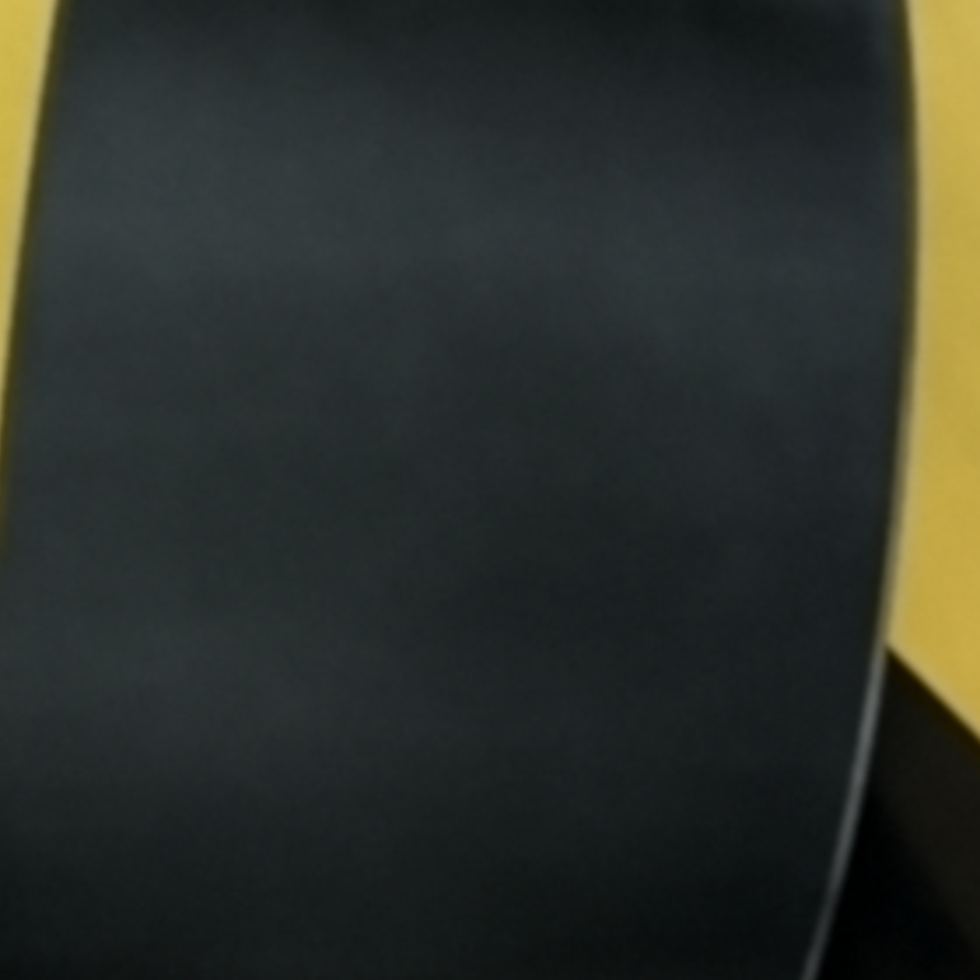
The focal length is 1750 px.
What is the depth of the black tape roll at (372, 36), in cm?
9.5
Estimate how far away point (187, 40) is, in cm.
9.7
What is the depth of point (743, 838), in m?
0.097
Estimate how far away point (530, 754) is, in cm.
9.5
